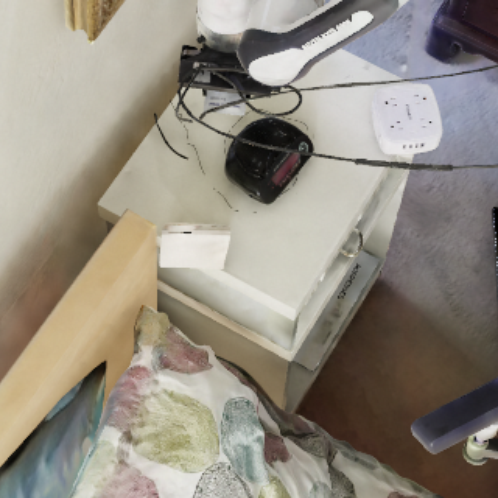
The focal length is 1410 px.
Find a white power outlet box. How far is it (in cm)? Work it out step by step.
Pixel: (396, 131)
Opposite edges: (406, 84), (406, 154)
Span in pixels = 154 - 84 = 70 px
True span ~ 11.6 cm
Distance = focal length * true span / span in pixels = 1410 * 11.6 / 70 = 233.7 cm
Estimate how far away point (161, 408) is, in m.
2.083
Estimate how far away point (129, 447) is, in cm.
203.8
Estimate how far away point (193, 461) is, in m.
2.045
